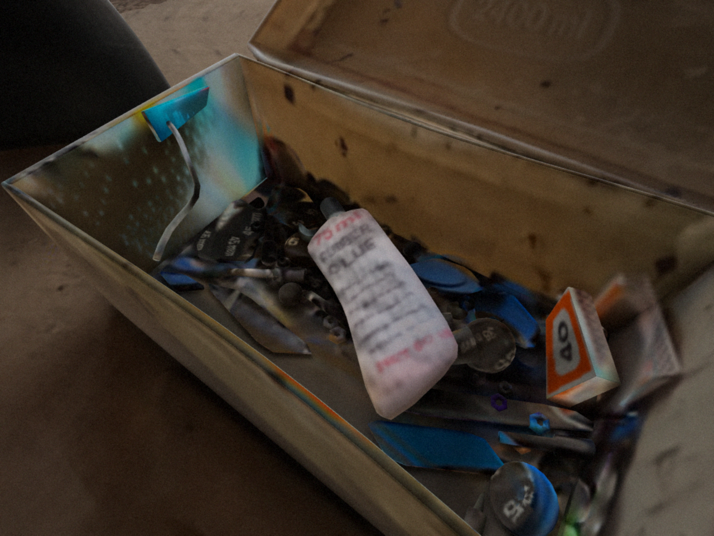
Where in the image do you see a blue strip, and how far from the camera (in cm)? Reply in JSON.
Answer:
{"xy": [445, 446], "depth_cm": 20.7}

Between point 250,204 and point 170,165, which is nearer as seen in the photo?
point 170,165

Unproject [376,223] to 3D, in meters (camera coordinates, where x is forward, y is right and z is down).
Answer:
(0.254, 0.012, -0.029)

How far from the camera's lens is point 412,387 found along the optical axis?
19.1 cm

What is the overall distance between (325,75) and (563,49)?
0.500 ft

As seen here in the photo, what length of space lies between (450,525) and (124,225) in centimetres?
24.4

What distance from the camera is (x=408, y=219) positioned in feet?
0.949

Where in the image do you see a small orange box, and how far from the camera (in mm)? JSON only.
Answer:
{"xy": [572, 317], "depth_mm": 231}

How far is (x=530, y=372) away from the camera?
23.5cm

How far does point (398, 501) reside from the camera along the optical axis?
0.124 metres

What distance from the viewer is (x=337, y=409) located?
0.725 ft

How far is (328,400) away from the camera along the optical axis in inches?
8.82

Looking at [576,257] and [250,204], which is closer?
[576,257]

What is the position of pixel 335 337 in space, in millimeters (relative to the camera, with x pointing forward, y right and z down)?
(245, -13, 43)

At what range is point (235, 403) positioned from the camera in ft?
0.690

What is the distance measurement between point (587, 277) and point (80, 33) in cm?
38.1

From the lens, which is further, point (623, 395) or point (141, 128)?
point (141, 128)

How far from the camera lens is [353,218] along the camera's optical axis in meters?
0.254

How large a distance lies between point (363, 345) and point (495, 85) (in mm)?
185
